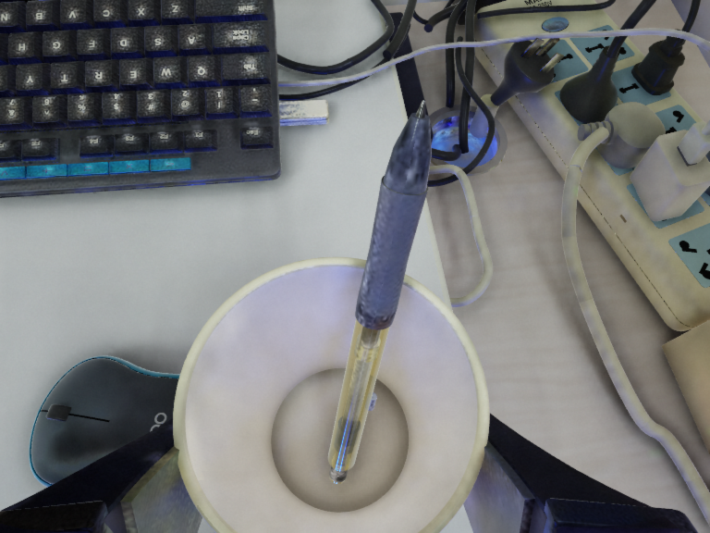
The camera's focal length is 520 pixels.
In the real scene, the pen @ (362, 356) and the black power plug @ (532, 75) are separated by twenty-seven centimetres, point to point.
The estimated depth of the white charger @ (662, 190) from the camera is thirty centimetres.
The 3D distance between the surface at (122, 374) and the white charger @ (662, 190) comes to thirty centimetres.
The distance between the camera and the surface at (332, 411) comes out to twenty centimetres.
The pen @ (362, 356) has a depth from the camera of fourteen centimetres.
The 3D distance between the surface at (526, 31) and the surface at (332, 411) comes to thirty-two centimetres.
